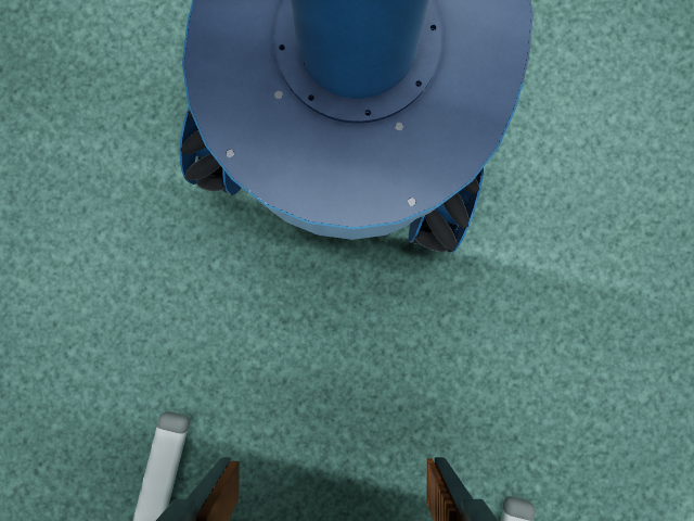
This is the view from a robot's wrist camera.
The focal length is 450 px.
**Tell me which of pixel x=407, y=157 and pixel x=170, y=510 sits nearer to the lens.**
pixel x=170, y=510

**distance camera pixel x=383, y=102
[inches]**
26.2 in

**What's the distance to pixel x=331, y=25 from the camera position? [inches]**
19.5 in

